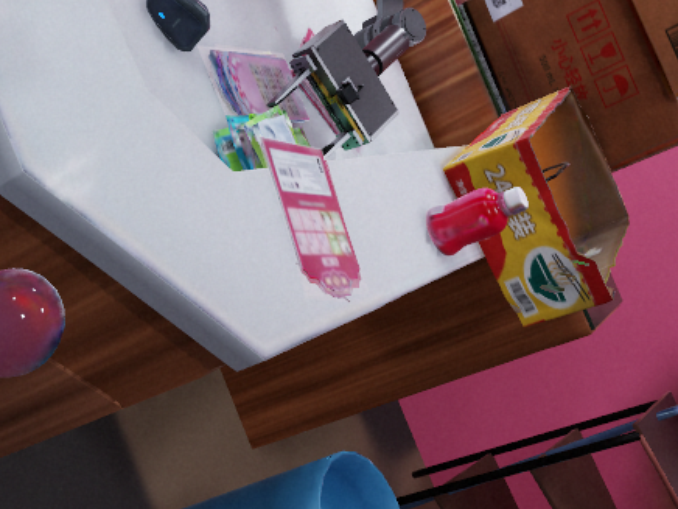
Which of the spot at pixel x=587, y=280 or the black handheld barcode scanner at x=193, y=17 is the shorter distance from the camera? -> The black handheld barcode scanner at x=193, y=17.
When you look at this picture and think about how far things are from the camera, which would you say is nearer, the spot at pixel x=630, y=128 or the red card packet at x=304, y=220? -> The nearer one is the red card packet at x=304, y=220.
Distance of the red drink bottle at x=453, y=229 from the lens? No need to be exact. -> Depth: 5 feet.
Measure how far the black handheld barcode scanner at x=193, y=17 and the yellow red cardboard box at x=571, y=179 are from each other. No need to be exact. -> That's roughly 3 feet.
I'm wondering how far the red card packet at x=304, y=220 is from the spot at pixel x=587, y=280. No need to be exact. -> It comes to 2 feet.
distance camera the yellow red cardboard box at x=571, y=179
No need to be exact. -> The yellow red cardboard box at x=571, y=179 sits about 6 feet away.
